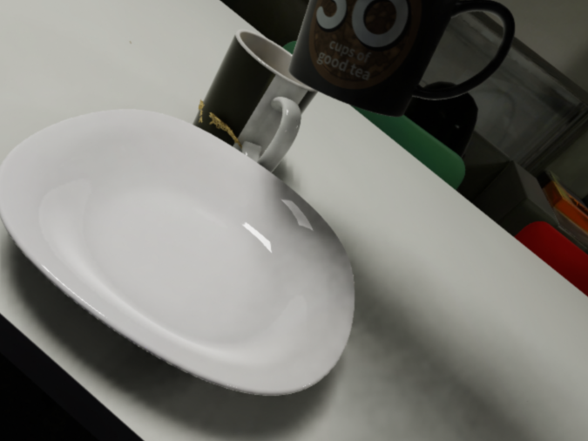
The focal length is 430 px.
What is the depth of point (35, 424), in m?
0.84
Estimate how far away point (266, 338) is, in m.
0.26
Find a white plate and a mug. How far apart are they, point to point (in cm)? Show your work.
White plate: pixel (147, 243), depth ≈ 27.2 cm
Mug: pixel (373, 34), depth ≈ 24.8 cm
Gap in the image plane ≈ 18.2 cm
Depth gap = 27.2 - 24.8 = 2.4 cm
Straight-line distance = sqrt(gap in the image plane^2 + depth gap^2) = sqrt(18.2^2 + 2.4^2) = 18.4 cm
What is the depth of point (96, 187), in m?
0.27
